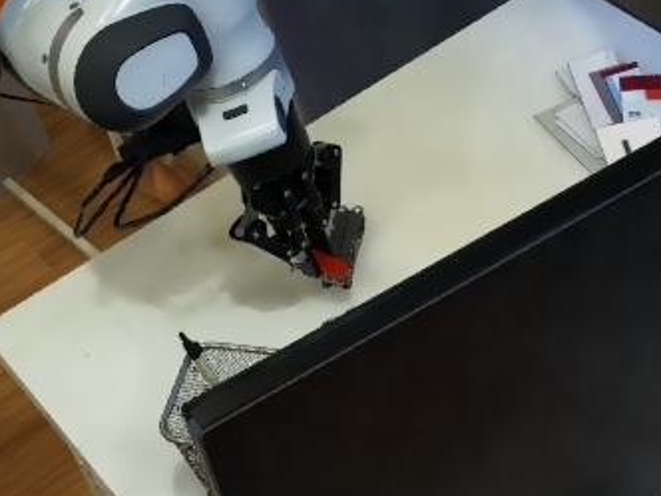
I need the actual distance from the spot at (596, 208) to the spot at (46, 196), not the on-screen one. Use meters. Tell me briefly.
Best guess: 1.91 m.
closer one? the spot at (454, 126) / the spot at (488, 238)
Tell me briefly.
Closer: the spot at (488, 238)
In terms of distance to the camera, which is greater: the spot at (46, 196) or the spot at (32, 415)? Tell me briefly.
Farther: the spot at (46, 196)
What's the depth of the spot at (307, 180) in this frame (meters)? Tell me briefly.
1.26 m from the camera.
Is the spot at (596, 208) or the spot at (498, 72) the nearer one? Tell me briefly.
Closer: the spot at (596, 208)
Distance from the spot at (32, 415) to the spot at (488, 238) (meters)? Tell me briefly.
1.58 m or so.
